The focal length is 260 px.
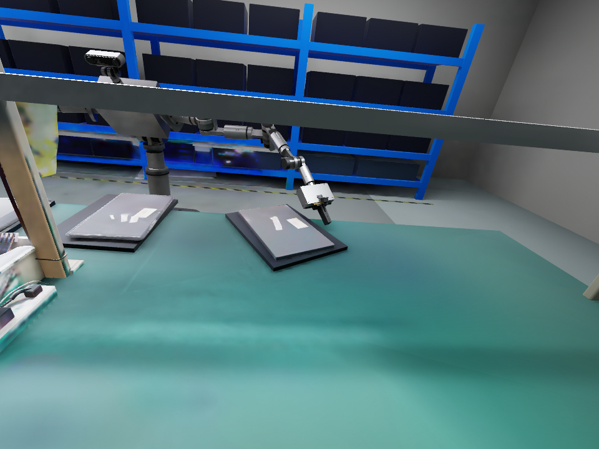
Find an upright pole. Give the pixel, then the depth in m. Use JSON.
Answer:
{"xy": [15, 146], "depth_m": 0.508}

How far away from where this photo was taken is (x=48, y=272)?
0.650 m

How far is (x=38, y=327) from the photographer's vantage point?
20.89 inches

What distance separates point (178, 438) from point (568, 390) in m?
0.768

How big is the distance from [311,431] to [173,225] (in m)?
0.813

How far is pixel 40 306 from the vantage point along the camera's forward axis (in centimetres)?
55.7

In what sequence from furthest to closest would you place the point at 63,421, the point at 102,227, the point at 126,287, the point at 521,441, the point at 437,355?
1. the point at 102,227
2. the point at 126,287
3. the point at 437,355
4. the point at 521,441
5. the point at 63,421

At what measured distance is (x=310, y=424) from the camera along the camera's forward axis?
0.454m

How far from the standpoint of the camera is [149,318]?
594 millimetres

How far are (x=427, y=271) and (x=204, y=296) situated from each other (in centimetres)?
71.8

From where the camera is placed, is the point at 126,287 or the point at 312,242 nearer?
the point at 126,287

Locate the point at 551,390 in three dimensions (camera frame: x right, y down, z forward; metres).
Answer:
(0.514, 0.342, 0.587)

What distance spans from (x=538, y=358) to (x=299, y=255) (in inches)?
24.82

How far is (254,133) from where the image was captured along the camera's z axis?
1318 mm

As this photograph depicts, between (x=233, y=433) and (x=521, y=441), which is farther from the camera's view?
(x=521, y=441)

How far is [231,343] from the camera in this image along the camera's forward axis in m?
0.568

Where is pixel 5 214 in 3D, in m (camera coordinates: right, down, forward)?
(-0.995, -0.035, 0.820)

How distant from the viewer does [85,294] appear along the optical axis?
628mm

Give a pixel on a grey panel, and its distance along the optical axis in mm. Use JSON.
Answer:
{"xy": [140, 216], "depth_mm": 942}
